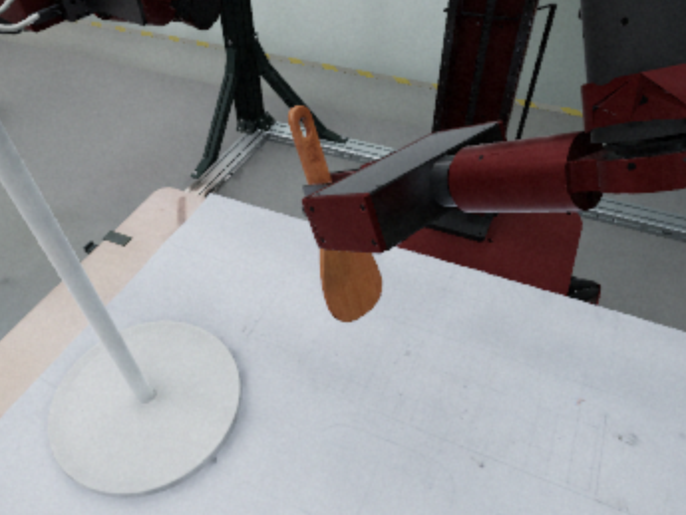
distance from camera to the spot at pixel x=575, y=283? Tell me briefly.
Approximately 1307 millimetres.
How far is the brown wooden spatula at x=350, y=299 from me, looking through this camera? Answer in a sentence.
Its depth is about 556 millimetres.
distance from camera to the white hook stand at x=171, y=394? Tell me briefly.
Around 576 millimetres.
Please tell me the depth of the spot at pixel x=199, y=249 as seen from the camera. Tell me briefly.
Roughly 752 millimetres.
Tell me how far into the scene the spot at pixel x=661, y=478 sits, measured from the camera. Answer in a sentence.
I'd estimate 531 millimetres.
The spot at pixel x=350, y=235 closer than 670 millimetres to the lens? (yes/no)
yes
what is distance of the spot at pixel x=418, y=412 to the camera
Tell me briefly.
Depth: 577 millimetres.
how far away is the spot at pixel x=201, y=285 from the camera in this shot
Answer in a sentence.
It's 704 millimetres away.
